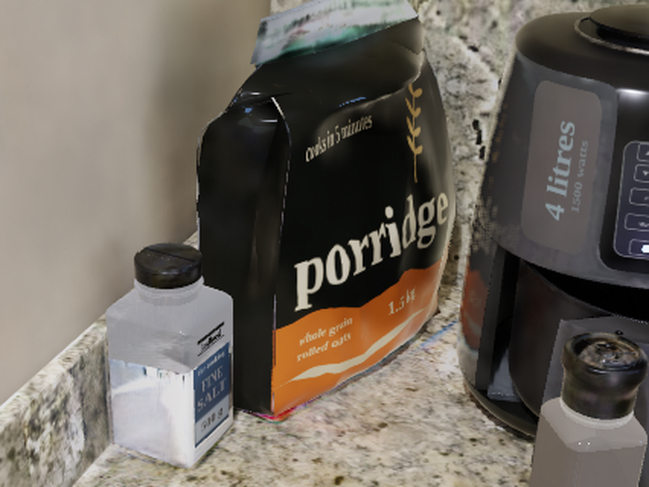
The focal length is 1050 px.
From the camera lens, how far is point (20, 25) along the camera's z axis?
26.82 inches

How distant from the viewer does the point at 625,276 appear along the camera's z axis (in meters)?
0.784

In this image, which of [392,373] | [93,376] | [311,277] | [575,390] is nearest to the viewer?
[575,390]

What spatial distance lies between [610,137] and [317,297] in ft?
0.894

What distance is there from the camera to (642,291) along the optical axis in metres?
0.949

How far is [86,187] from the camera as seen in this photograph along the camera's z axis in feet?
2.608

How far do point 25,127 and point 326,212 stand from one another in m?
0.271

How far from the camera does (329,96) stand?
85.9cm

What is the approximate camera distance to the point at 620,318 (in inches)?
29.88

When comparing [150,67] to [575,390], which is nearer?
[575,390]

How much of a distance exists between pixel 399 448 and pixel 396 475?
38 millimetres

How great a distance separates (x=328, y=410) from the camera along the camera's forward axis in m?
0.923

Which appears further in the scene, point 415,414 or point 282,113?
point 415,414

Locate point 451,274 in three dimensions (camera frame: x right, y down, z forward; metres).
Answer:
(0.138, 0.034, 1.150)

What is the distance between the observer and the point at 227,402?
0.870 metres

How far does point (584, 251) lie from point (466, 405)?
214 millimetres

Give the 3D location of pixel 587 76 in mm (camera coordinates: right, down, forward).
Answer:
(189, -120, 771)

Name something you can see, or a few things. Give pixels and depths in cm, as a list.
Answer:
- small grey bottle [584, 455]: 68.6 cm
